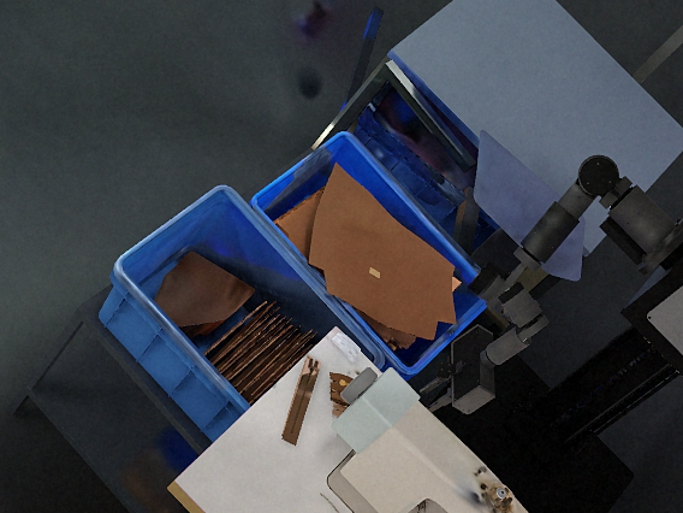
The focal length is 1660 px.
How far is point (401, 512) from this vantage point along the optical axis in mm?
3179

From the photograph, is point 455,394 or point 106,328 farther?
point 106,328

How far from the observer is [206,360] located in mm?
3286

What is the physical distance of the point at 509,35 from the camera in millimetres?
4505

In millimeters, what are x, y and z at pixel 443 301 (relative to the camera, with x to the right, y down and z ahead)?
(223, 99, 3654)

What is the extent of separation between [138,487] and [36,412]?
325 mm

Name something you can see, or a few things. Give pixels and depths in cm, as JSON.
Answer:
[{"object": "white sewing machine", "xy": [462, 505], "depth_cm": 307.0}, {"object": "brown panel", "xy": [356, 242], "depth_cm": 363.3}, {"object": "brown zipper", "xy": [304, 383], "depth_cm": 327.4}, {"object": "grey sewing machine handwheel", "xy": [357, 389], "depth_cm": 309.4}]

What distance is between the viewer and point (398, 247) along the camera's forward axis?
3.69m

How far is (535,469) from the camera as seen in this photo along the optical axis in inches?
158.42

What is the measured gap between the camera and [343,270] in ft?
11.72

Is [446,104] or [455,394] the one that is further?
[446,104]

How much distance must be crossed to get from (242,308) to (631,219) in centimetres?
88.6

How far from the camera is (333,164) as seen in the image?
3.82 metres

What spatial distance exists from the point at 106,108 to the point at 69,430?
1.04 m

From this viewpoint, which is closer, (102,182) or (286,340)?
(286,340)

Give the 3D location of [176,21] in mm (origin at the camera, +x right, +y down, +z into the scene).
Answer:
(-464, -660, 4676)

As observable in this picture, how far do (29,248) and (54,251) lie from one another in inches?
2.53

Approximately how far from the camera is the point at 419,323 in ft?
11.79
